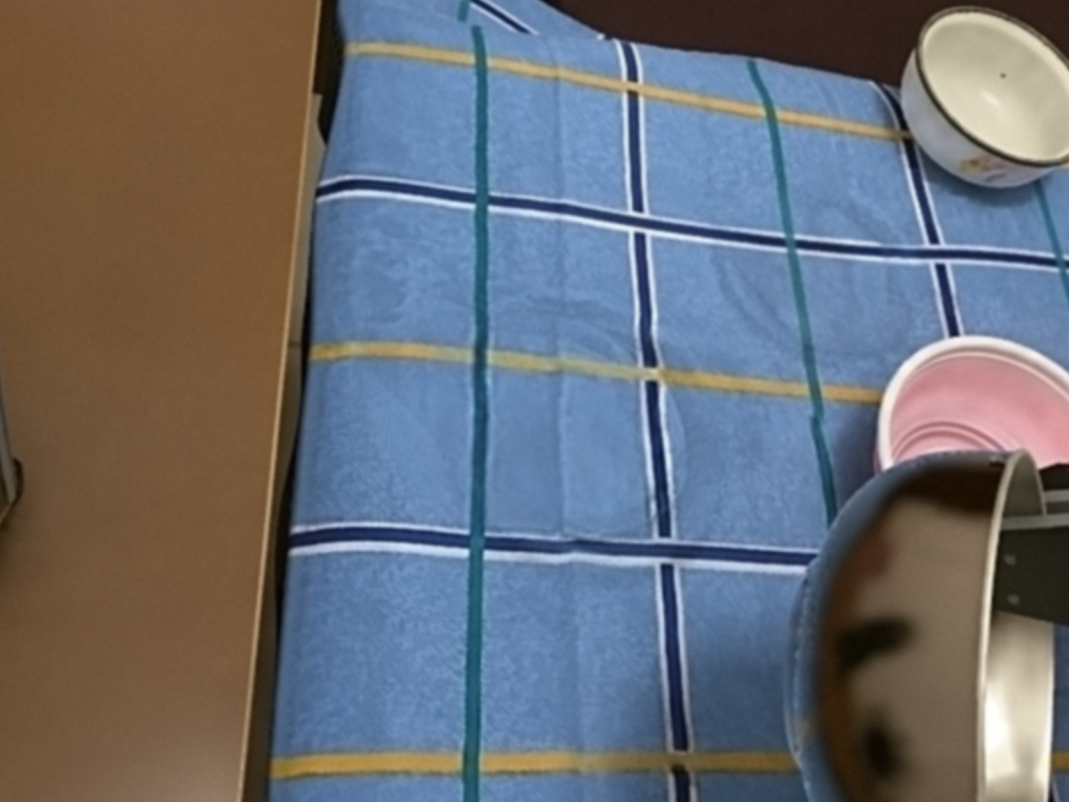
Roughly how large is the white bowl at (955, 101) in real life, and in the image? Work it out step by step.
Physical size ≈ 10.0 cm
Edges: (921, 30), (1056, 165)
Apparent size = √((1056 - 921)² + (165 - 30)²) = 191 px
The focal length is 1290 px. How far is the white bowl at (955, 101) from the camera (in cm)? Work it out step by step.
Distance from the camera = focal length · physical size / apparent size = 1290 · 10.0 / 191 = 67.5 cm
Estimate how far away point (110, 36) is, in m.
0.524
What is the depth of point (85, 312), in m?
0.458
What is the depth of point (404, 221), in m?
0.574
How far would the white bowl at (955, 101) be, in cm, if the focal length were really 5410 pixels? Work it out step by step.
Distance from the camera = focal length · physical size / apparent size = 5410 · 10.0 / 191 = 283.2 cm
